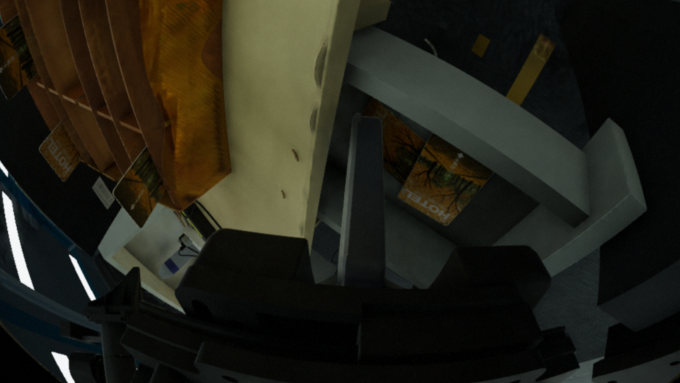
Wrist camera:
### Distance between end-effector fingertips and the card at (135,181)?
15.6cm

